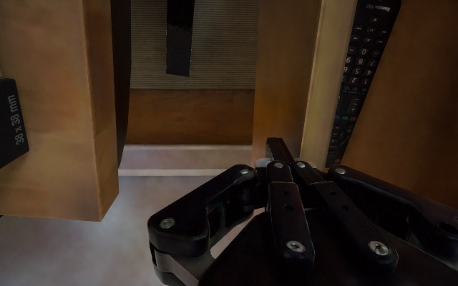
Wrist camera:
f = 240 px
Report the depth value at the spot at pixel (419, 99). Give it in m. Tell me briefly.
Depth: 0.323 m.

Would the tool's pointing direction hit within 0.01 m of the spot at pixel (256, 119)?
no

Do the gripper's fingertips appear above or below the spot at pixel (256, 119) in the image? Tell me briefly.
In the image, the gripper's fingertips are below the spot at pixel (256, 119).

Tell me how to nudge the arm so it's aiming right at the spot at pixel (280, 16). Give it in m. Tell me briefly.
Roughly 0.012 m to the right and 0.090 m up.

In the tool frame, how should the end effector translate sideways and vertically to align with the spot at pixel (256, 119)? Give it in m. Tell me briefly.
You'd move 0.008 m to the right and 0.028 m down.

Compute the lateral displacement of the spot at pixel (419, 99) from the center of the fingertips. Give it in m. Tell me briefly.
Around 0.228 m to the right.

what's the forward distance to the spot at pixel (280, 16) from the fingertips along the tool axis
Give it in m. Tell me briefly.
That'd be 0.065 m.

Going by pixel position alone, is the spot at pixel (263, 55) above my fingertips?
Yes.

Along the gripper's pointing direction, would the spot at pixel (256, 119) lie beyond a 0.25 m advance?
no

